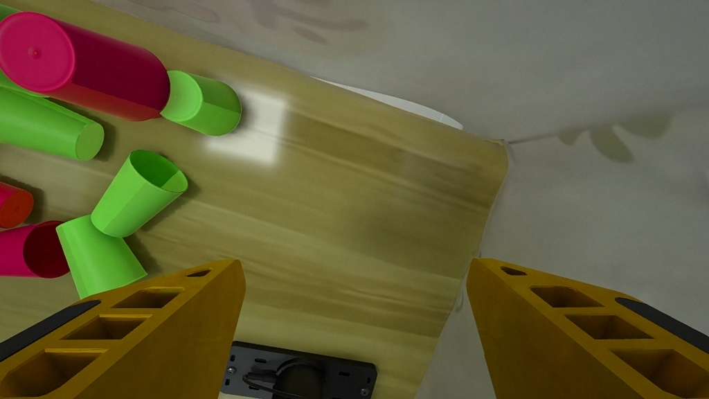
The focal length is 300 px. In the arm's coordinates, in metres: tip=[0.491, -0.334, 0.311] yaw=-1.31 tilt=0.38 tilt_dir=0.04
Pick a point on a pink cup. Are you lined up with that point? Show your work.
Pink cup: at (82, 66)
Spot straight below the gripper: (335, 180)
Gap right in the image ≈ -0.147 m
Gap up in the image ≈ 0.087 m
Image right, in the arm's axes = (cos(yaw), sin(yaw)) = (cos(-1.31), sin(-1.31)) = (0.258, -0.966)
Image up, in the arm's axes = (-sin(yaw), cos(yaw)) = (0.966, 0.258)
Move = gap right × image right + gap up × image up = -0.147 × (0.258, -0.966) + 0.087 × (0.966, 0.258) = (0.046, 0.164) m
Target = tip + move = (0.491, -0.334) + (0.046, 0.164) = (0.537, -0.170) m
Length of the move = √(0.046² + 0.164²) = 0.170 m
Lined up (within 0.02 m)? 0.170 ≥ 0.02, so no
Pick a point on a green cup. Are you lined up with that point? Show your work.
Green cup: at (155, 176)
Spot straight below the gripper: (335, 180)
Gap right in the image ≈ -0.204 m
Gap up in the image ≈ 0.008 m
Image right, in the arm's axes = (cos(yaw), sin(yaw)) = (cos(-1.31), sin(-1.31)) = (0.258, -0.966)
Image up, in the arm's axes = (-sin(yaw), cos(yaw)) = (0.966, 0.258)
Move = gap right × image right + gap up × image up = -0.204 × (0.258, -0.966) + 0.008 × (0.966, 0.258) = (-0.045, 0.199) m
Target = tip + move = (0.491, -0.334) + (-0.045, 0.199) = (0.446, -0.135) m
Length of the move = √((-0.045)² + 0.199²) = 0.204 m
Lined up (within 0.02 m)? 0.204 ≥ 0.02, so no
